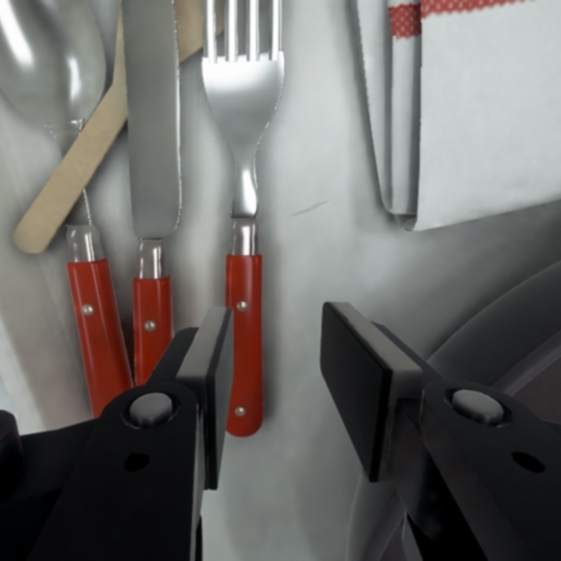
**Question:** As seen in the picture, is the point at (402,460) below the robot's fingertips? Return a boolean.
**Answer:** True

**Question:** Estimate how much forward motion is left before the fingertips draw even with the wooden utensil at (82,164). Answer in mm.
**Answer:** 40 millimetres

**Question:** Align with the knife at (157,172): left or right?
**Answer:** Left

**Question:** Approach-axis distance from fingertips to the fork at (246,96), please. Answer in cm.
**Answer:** 4.4 centimetres

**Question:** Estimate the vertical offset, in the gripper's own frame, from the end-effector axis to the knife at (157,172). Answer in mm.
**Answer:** 46 millimetres up

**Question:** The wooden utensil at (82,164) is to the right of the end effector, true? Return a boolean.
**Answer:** False

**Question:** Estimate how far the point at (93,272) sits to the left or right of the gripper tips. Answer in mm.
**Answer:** 68 millimetres to the left

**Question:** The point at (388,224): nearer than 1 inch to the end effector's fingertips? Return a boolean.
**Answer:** False

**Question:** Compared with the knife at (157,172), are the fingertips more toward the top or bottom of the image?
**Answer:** Bottom

